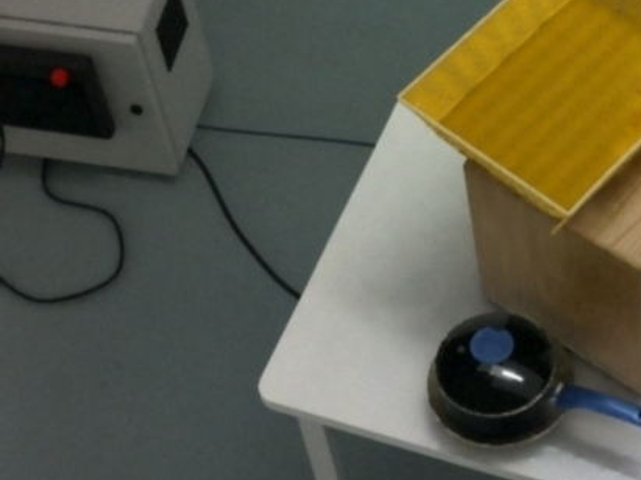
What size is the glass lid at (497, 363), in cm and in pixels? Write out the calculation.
Real span: about 17.1 cm
Edge pixels: (435, 374), (553, 354)
Span in the image = sqrt((553 - 435)^2 + (374 - 354)^2) = 120 px
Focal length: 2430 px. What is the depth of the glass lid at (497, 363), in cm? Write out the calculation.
Distance = focal length * real span / span in the image = 2430 * 17.1 / 120 = 346.3 cm
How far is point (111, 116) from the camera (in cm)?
460.9
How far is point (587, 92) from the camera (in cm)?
344.8
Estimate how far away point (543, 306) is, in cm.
355.0
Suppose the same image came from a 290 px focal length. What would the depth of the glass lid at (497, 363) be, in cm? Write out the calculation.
Distance = focal length * real span / span in the image = 290 * 17.1 / 120 = 41.3 cm
